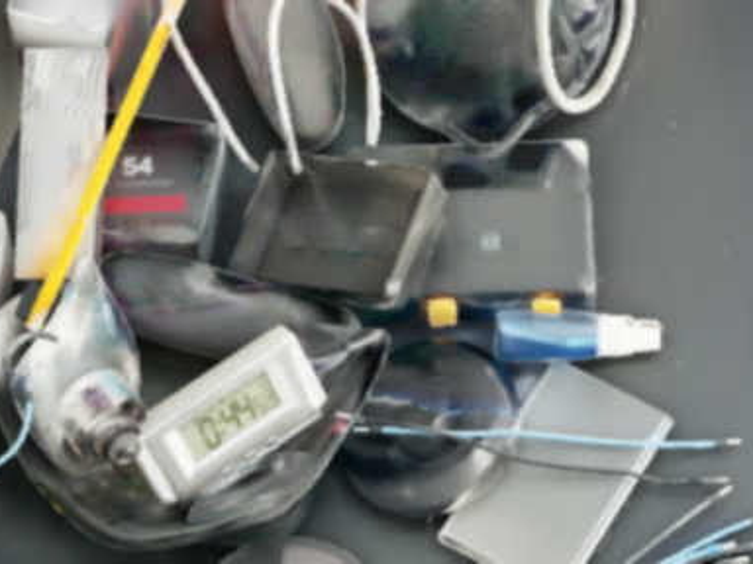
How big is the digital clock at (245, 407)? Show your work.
Real size ~ 10.8 cm
Edge pixels: (143, 475), (309, 365)
Apparent size = sqrt((309 - 143)**2 + (475 - 365)**2) = 199 px
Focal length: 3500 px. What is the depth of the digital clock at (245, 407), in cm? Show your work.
Depth = focal length * real size / apparent size = 3500 * 10.8 / 199 = 189.9 cm
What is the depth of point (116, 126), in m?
1.95
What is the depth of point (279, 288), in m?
1.95
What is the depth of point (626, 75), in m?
2.06
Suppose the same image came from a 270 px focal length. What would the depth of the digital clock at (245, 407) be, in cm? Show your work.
Depth = focal length * real size / apparent size = 270 * 10.8 / 199 = 14.7 cm
